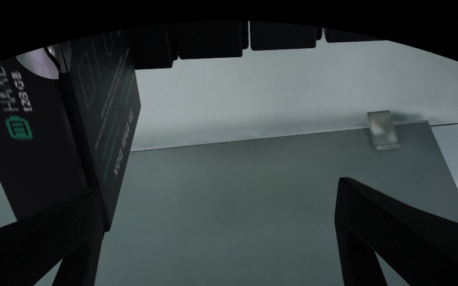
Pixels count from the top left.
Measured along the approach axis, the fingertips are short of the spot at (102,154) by 8.9 centimeters.
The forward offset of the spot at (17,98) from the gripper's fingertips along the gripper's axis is 6.3 centimeters.
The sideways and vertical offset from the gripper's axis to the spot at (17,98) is 7.5 centimeters to the left and 0.3 centimeters up.
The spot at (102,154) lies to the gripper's left.
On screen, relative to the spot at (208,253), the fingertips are higher.
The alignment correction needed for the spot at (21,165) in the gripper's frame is 8.3 centimeters to the left and 3.0 centimeters down.
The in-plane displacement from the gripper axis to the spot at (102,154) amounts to 5.4 centimeters to the left and 3.5 centimeters down.
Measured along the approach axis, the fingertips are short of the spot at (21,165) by 7.0 centimeters.
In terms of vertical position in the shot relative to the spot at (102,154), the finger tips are further down.
